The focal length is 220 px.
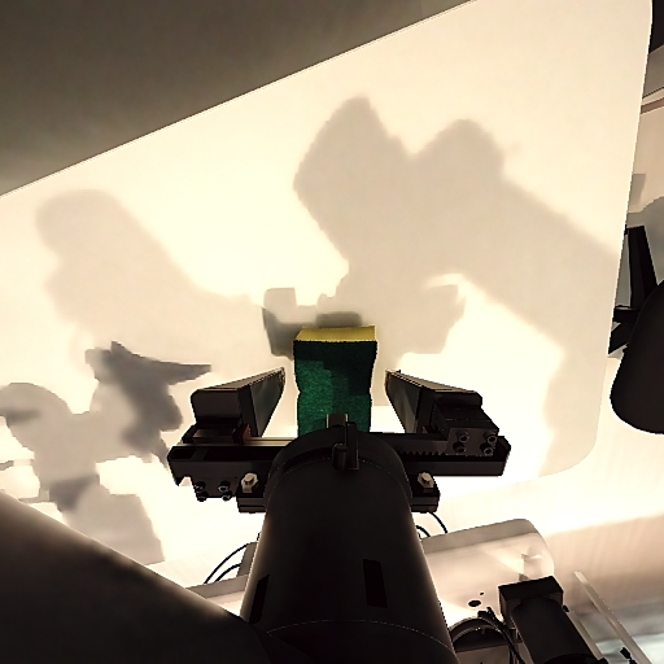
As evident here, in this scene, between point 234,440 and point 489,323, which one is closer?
point 234,440

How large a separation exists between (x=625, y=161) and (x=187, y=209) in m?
0.334

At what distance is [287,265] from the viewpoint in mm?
186

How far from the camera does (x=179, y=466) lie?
0.108m

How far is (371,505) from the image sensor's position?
6.8 cm

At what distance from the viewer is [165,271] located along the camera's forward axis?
7.32 inches

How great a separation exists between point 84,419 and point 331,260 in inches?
12.22

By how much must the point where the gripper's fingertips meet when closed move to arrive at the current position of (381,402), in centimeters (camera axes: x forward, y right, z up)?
(3.7, 5.1, -4.0)

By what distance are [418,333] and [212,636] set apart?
0.688ft

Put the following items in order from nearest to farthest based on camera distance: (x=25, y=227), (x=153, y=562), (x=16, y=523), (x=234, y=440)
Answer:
1. (x=16, y=523)
2. (x=234, y=440)
3. (x=25, y=227)
4. (x=153, y=562)

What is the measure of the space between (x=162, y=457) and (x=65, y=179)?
10.82 inches

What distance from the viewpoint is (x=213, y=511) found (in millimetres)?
290

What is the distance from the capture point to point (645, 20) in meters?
0.139

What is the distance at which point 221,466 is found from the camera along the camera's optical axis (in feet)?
0.355

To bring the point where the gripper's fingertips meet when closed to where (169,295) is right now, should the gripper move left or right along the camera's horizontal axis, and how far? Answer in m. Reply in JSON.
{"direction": "left", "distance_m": 0.145}

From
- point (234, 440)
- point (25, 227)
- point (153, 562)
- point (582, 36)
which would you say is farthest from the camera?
point (153, 562)

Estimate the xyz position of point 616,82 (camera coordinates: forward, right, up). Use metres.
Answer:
(0.149, 0.193, 0.170)

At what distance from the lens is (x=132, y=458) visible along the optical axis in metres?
0.256

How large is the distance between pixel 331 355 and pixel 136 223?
0.609 ft

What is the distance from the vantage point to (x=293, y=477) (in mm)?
80

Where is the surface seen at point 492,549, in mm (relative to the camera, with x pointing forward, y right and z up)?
(278, 202, -274)

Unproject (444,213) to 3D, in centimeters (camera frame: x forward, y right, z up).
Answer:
(17.5, 8.9, 9.4)

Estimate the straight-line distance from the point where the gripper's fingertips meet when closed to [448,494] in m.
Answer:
0.248

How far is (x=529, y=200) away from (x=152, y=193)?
291mm

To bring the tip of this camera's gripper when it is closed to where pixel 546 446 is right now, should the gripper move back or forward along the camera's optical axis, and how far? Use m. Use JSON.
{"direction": "forward", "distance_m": 0.063}

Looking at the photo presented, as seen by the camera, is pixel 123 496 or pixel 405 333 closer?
pixel 405 333

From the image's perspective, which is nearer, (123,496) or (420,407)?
(420,407)
